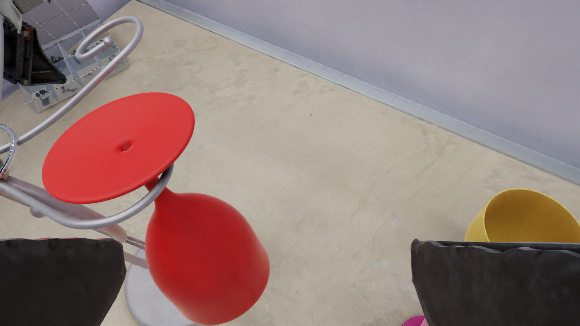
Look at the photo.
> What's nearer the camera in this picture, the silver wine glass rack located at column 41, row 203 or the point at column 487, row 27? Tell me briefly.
The silver wine glass rack located at column 41, row 203, it seems.
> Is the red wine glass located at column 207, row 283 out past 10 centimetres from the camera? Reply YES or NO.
YES
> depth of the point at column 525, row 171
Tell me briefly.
The camera is 49.1 centimetres from the point at column 525, row 171.
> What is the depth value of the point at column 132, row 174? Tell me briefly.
Somewhere near 14.6 centimetres.
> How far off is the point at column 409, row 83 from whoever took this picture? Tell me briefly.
Maybe 56.3 centimetres.
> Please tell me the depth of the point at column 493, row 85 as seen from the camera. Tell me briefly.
Close to 47.5 centimetres.
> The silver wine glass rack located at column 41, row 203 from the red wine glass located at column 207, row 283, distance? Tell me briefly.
roughly 10.6 centimetres
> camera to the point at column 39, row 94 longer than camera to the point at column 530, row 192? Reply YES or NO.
YES
